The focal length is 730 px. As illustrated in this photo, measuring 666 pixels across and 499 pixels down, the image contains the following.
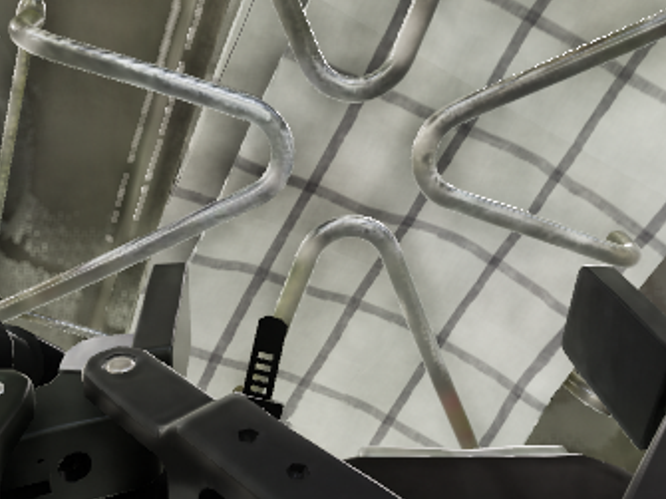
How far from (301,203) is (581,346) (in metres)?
0.120

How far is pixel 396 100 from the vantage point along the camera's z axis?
0.245 meters

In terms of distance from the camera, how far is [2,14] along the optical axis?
0.253m

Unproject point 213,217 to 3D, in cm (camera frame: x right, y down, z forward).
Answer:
(-3.7, -1.0, 22.3)

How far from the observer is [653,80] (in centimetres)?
26.0

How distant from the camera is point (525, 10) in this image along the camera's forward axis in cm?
24.5

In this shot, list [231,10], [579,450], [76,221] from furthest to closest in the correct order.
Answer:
[579,450]
[76,221]
[231,10]

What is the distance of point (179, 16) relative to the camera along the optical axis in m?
0.261

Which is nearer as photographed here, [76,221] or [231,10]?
[231,10]

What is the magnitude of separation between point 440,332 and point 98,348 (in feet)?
0.607

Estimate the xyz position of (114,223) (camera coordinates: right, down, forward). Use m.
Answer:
(-0.087, -0.010, 0.283)

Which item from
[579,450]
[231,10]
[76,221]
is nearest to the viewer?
[231,10]

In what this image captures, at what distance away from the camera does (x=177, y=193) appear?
0.816ft

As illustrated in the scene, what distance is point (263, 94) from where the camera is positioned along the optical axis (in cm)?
24.7

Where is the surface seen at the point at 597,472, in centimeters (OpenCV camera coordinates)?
(3.5, 3.0, 9.9)

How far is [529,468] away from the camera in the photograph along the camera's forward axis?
9.9cm

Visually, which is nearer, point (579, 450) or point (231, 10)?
point (231, 10)

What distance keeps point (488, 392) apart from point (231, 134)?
0.145 m

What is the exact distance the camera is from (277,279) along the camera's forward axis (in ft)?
0.870

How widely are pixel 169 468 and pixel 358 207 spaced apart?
171 millimetres

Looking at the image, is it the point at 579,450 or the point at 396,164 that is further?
the point at 579,450

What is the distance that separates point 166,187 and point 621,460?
25.5cm

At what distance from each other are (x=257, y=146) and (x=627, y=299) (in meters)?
0.133
